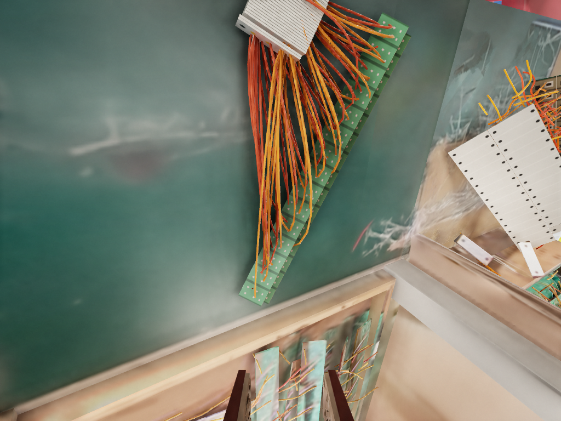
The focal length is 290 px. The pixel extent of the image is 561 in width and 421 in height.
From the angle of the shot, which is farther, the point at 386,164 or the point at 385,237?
the point at 385,237

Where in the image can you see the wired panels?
(310,385)

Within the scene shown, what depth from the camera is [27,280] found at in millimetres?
191

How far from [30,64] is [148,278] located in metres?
0.15

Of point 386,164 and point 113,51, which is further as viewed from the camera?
point 386,164

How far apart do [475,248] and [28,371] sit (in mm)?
495

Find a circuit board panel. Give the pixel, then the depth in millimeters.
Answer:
(487, 172), 372 millimeters

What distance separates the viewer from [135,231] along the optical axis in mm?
214

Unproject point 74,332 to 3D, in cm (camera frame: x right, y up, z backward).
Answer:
(-15.4, -9.1, -22.1)

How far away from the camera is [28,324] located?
0.664 feet

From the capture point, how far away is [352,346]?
44.6 centimetres

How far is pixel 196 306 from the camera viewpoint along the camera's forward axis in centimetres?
27.0

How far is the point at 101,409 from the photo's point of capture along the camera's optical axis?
0.760ft

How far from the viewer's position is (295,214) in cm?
26.3

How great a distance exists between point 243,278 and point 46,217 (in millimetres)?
162

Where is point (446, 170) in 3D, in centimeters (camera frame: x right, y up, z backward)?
(22.0, 5.3, -39.0)

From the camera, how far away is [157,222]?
220 millimetres

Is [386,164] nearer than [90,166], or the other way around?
[90,166]

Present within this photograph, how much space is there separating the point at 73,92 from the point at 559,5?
1351 mm
